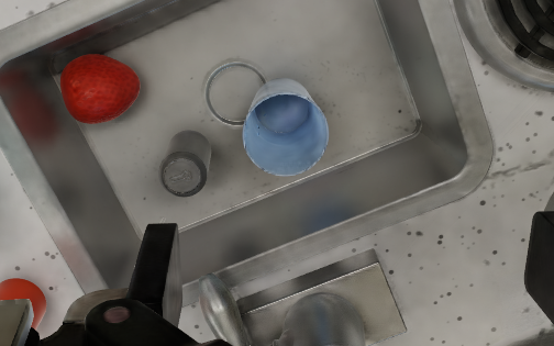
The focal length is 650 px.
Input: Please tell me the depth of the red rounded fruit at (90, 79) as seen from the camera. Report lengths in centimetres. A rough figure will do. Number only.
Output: 38
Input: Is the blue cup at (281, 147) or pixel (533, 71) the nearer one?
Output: pixel (533, 71)
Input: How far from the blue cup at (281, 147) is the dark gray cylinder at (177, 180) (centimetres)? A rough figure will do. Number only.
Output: 7
